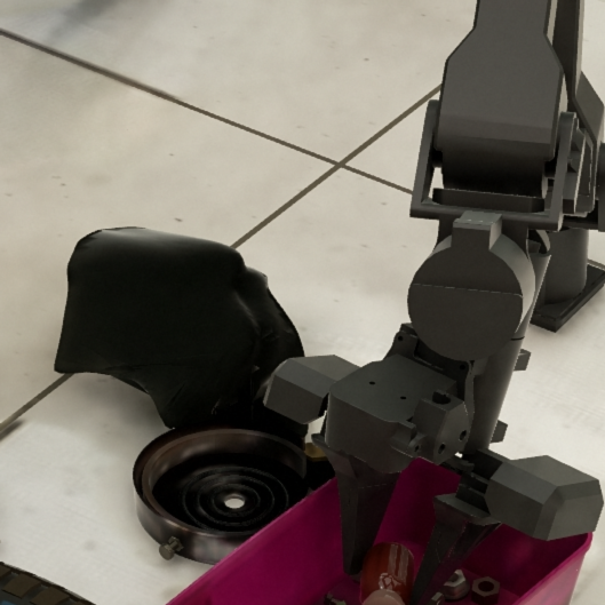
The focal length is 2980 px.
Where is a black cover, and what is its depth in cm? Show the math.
Position in the image: (184, 333)
Opposite edges: (64, 315), (302, 347)
Size in the image = √((302 - 64)² + (347 - 315)²) = 240 px
Real size ≈ 14.1 cm
Depth = focal length · real size / size in the image = 2980 · 14.1 / 240 = 175.1 cm
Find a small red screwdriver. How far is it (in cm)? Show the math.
Position in the image: (397, 565)
Opposite edges: (359, 597), (409, 603)
Size in the image = √((409 - 359)² + (603 - 597)²) = 50 px
Real size ≈ 2.7 cm
Depth = focal length · real size / size in the image = 2980 · 2.7 / 50 = 160.9 cm
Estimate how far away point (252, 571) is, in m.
1.59
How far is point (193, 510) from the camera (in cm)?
170.3
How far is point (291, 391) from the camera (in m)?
1.58
